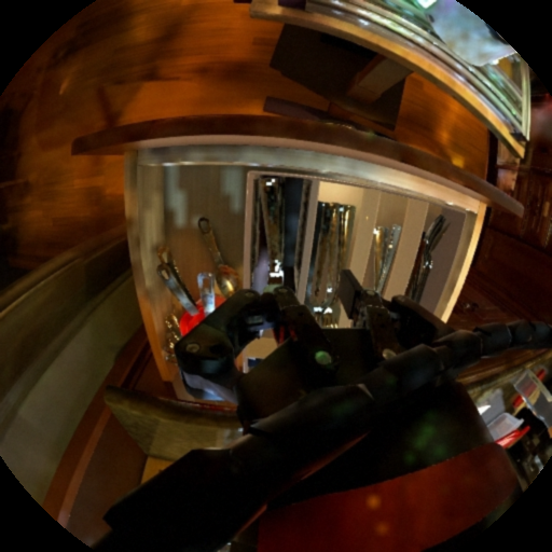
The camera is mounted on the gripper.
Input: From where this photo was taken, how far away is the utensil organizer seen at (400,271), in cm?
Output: The range from the camera to the utensil organizer seen at (400,271) is 28.2 centimetres.
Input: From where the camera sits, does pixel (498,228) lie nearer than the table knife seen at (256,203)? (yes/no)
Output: No
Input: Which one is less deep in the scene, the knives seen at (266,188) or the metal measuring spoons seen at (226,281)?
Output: Between the metal measuring spoons seen at (226,281) and the knives seen at (266,188), the nearer to the camera turns out to be the knives.
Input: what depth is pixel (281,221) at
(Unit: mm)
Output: Pixel (281,221) sits 257 millimetres from the camera.
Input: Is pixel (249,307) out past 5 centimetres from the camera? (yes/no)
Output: Yes
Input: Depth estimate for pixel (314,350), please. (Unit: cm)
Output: The depth of pixel (314,350) is 7.6 centimetres.
